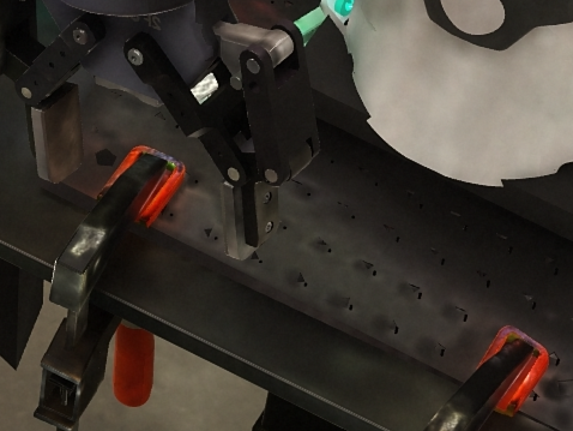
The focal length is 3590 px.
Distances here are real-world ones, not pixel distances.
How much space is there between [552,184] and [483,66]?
81 mm

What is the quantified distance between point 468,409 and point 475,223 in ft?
0.478

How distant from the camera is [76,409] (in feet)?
5.871

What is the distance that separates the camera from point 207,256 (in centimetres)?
177.0

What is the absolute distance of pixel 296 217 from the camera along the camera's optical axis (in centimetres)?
178.9

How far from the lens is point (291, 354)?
5.740 feet

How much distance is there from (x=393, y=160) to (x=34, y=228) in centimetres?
18.6

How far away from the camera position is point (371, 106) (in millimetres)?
1779

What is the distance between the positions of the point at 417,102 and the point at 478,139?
0.115ft

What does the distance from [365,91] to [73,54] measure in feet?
1.431

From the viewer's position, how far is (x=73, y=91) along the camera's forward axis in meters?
1.414

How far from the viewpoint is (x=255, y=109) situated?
4.345 feet

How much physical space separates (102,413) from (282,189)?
915 millimetres

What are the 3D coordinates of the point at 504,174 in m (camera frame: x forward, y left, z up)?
(1.762, -0.107, 0.020)

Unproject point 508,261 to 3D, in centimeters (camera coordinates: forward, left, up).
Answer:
(178.9, -11.1, -2.3)

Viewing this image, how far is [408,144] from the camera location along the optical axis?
1.767m

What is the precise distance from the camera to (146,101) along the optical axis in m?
1.362

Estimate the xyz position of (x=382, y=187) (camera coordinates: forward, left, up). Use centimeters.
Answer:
(180.6, -4.8, 1.4)
